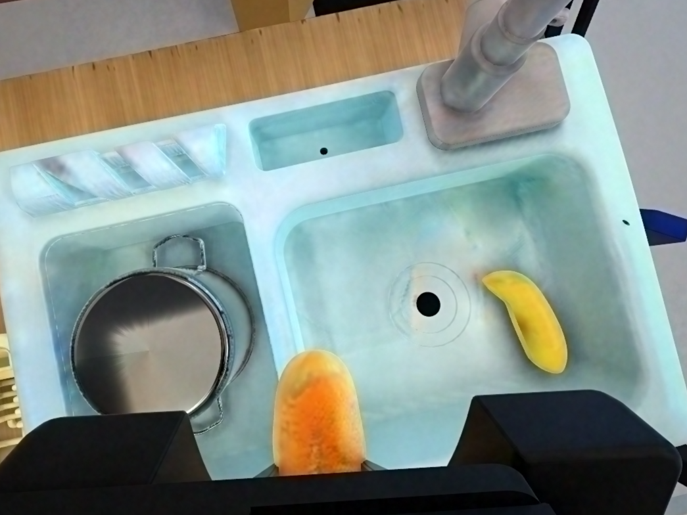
Straight-line distance, the silver metal pot at (114, 356) to the orange brown hot dog bun at (307, 381)?
a. 12 cm
b. 19 cm
a
Give me the depth of the silver metal pot at (114, 356).
a. 18 cm
b. 10 cm
a
How far back from the lens is the yellow banana at (513, 286)?
a. 26 cm
b. 48 cm
a
please estimate depth for the orange brown hot dog bun at (307, 381)
a. 27 cm
b. 19 cm
c. 13 cm
d. 39 cm
c
